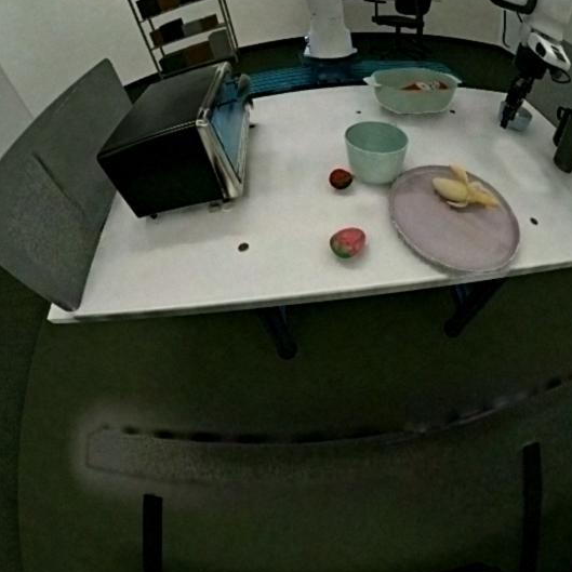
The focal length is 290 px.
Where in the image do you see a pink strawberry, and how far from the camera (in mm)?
[338,244], 440 mm

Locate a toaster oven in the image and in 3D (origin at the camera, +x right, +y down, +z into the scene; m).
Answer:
(187,162), at (-0.172, -0.217, 0.466)

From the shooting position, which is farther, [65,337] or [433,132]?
[65,337]

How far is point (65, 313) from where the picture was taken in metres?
0.50

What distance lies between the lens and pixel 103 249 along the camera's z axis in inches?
22.74

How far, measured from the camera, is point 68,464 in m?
0.85

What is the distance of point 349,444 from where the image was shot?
81.4cm

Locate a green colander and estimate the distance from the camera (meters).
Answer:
[427, 101], 0.602 meters

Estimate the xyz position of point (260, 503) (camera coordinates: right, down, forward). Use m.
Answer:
(-0.076, 0.686, 0.751)

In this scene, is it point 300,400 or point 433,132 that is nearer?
point 433,132

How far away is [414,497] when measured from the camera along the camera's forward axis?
686 mm

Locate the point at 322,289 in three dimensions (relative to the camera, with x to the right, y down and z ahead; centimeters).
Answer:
(5.6, 0.5, 44.8)

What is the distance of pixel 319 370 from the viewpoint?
954 millimetres

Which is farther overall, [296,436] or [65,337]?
[65,337]

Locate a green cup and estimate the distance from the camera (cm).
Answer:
[389,144], 55.5 cm

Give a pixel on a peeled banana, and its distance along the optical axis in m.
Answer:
(442,186), 0.474 m

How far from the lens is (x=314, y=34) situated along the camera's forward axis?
27.86 inches

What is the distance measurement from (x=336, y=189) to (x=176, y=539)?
116.5 centimetres

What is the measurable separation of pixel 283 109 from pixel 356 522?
4.161ft

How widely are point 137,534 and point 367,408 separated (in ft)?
3.14

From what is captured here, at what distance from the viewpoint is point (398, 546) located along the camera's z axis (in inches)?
23.94

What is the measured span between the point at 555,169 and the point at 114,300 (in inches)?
43.90
